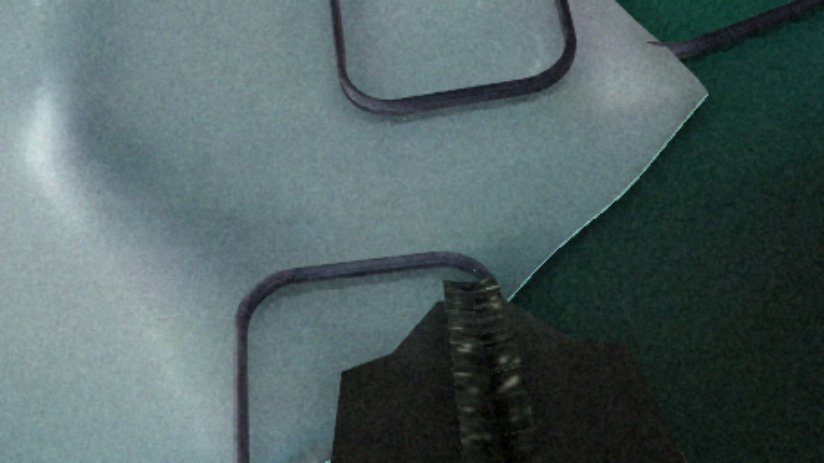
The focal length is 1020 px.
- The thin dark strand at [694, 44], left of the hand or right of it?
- right
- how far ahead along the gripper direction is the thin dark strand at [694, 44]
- 32 millimetres
